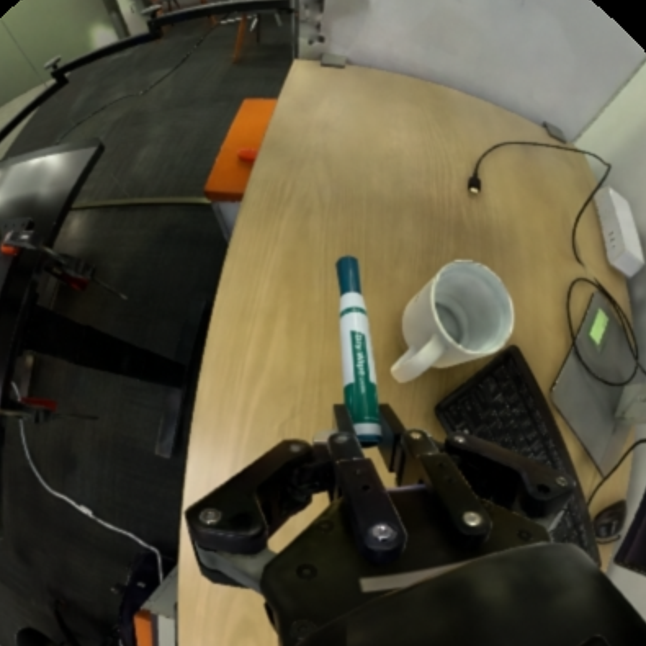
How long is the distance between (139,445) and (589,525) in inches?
52.17

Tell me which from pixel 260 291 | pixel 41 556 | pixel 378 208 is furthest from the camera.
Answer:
pixel 41 556

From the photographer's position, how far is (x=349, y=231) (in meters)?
0.393

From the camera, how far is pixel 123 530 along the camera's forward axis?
0.877m

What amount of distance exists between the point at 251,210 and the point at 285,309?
14.9 centimetres

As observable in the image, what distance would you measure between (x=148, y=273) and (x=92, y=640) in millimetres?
1890

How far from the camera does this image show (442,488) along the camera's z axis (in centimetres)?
7.9

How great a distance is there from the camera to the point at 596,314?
0.390m

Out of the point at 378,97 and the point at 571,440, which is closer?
the point at 571,440

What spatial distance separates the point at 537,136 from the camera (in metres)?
0.517

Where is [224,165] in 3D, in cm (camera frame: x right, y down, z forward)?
(-23.2, -38.9, 68.0)

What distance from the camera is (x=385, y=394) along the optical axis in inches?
13.38

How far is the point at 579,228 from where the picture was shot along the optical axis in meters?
0.450

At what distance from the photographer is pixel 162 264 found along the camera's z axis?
1191 millimetres

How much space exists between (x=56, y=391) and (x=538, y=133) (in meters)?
1.882

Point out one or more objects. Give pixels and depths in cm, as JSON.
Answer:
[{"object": "marker", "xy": [352, 316], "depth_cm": 18.9}, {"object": "white box", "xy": [620, 233], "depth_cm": 39.7}, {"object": "white mug", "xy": [457, 319], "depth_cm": 34.8}]

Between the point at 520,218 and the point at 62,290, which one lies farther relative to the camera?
the point at 62,290

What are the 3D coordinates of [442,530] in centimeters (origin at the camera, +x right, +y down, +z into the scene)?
(3.4, 5.5, 6.8)
